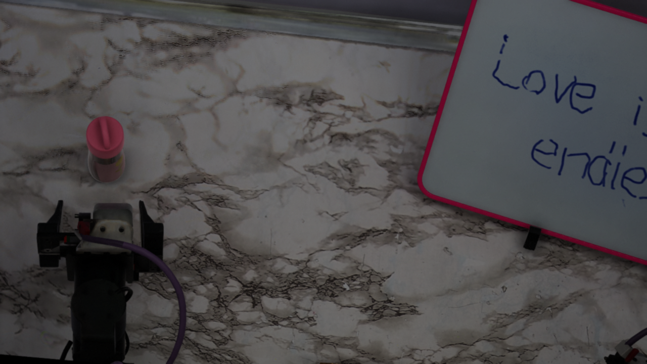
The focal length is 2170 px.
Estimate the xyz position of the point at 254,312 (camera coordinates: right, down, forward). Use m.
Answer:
(-0.080, 0.151, 2.520)

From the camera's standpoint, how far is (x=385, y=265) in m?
2.549

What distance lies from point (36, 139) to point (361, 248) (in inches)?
15.90

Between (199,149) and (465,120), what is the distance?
0.321 metres

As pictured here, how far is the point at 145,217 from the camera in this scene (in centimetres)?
244.5

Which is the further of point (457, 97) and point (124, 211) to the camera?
point (457, 97)

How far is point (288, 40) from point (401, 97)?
154 mm

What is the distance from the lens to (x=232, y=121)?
2.588 metres

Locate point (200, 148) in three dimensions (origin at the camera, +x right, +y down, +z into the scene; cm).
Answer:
(-14.6, -3.9, 257.4)

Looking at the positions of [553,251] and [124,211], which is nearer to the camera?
[124,211]

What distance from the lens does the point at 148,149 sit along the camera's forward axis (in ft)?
8.427

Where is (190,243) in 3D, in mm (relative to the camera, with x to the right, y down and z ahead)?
(-155, 72, 2538)

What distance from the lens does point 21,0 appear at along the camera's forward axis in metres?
2.628

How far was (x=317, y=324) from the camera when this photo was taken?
2521mm

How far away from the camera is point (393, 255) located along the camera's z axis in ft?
8.379

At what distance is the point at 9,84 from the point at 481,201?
57.5 cm

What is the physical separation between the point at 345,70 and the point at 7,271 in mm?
471

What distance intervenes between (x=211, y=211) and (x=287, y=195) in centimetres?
9.2

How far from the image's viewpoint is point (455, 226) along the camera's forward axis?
8.433ft

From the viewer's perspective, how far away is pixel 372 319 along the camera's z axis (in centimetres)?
252.8
